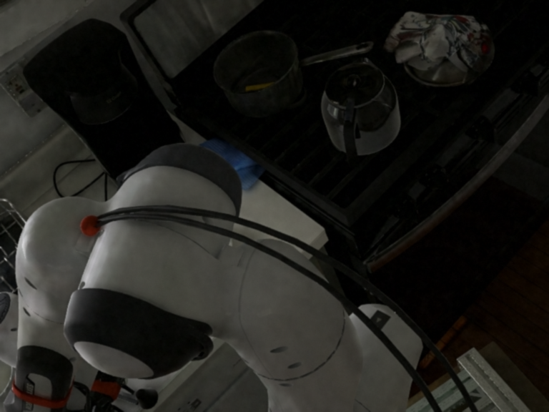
Question: How far away does the saucepan near (241, 56) sit from the point where this was shot? Report lengths in inches. Reply in plain English.
Answer: That's 56.5 inches.

Question: How far away does the glass coffee pot near (357, 121) sit from the point where this was shot? Report lengths in inches. Reply in plain English.
Answer: That's 45.4 inches.

Question: How far away does the black coffee maker near (85, 94) sit from the point where this was shot? Report lengths in inches. Reply in plain English.
Answer: That's 45.1 inches.

Question: How far away does the stove grate near (390, 177) sit from the point where this was shot? Report lengths in inches. Reply in plain English.
Answer: That's 46.9 inches.

Question: How far away does the spot at (175, 386) sit from the point where this was shot? Report lengths in inches. Reply in plain English.
Answer: That's 44.8 inches.

